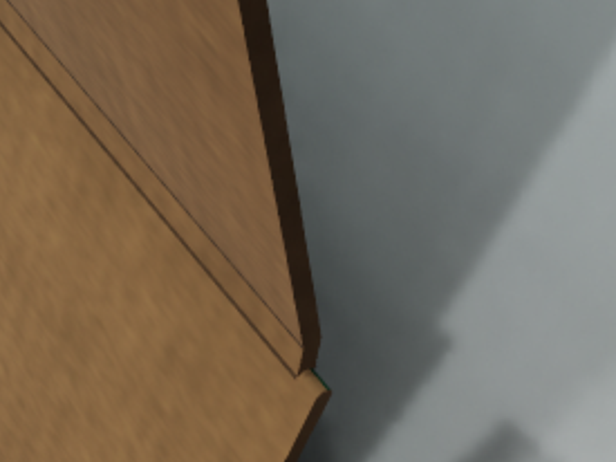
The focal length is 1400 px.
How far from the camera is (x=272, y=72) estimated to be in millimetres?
118

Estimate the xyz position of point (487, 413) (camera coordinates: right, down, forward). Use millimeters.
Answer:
(22, 23, 173)

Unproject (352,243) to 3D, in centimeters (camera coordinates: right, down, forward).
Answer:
(0.6, 0.2, 18.7)

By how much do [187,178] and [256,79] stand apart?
41 mm

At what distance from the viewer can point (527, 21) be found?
172 millimetres

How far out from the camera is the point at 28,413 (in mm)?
209

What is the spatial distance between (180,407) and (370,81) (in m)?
0.049

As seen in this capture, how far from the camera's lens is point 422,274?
18.0 centimetres

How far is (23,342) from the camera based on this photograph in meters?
0.205

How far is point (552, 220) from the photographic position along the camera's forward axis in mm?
169

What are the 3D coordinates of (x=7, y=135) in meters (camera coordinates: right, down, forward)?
(-0.042, -0.013, 0.197)

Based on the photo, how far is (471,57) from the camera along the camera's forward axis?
177mm

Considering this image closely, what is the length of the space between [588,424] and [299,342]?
0.121ft

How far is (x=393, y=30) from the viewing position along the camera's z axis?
7.26 inches

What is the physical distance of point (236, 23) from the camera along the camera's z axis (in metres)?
0.113
